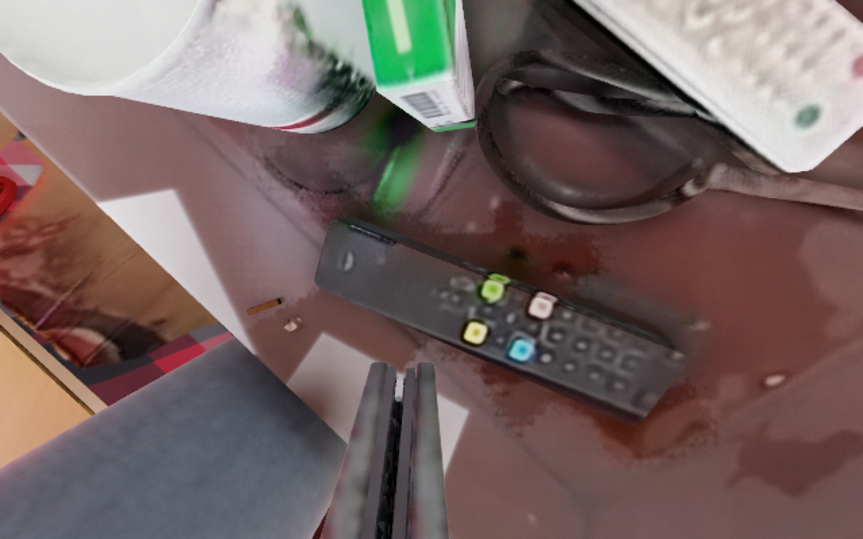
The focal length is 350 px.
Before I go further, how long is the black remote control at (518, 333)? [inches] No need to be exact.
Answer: approx. 7 inches
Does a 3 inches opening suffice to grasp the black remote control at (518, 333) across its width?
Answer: yes
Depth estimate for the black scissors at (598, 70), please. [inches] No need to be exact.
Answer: approx. 5 inches
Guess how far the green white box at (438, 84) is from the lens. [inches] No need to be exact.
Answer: approx. 4 inches
